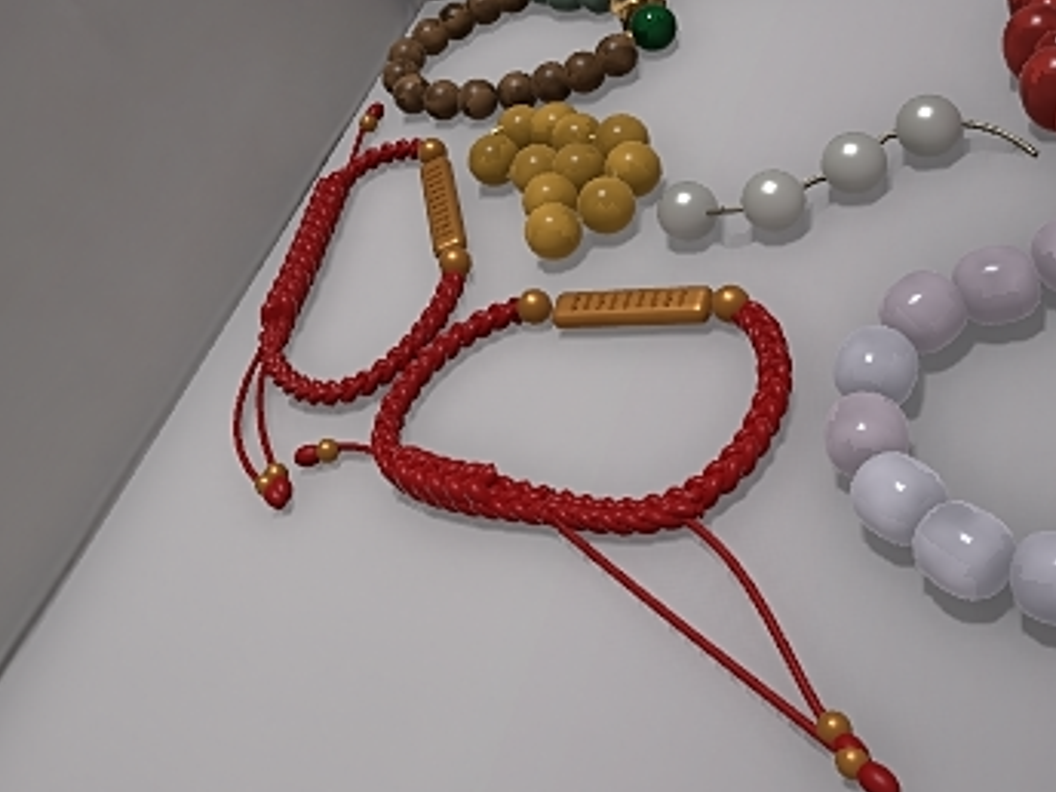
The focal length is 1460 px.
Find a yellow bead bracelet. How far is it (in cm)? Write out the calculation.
Location: (551, 155)
Edges: (522, 202), (632, 116)
Apparent span = sqrt((632 - 522)^2 + (202 - 116)^2) = 140 px
Actual span ≈ 2.8 cm
Depth = focal length * actual span / apparent span = 1460 * 2.8 / 140 = 29.2 cm
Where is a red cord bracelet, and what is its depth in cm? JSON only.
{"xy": [544, 508], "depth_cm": 23.3}
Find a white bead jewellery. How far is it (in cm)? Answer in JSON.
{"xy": [848, 155], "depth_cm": 25.5}
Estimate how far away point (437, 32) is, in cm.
36.1
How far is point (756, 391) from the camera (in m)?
0.238
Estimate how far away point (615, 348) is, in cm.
26.0
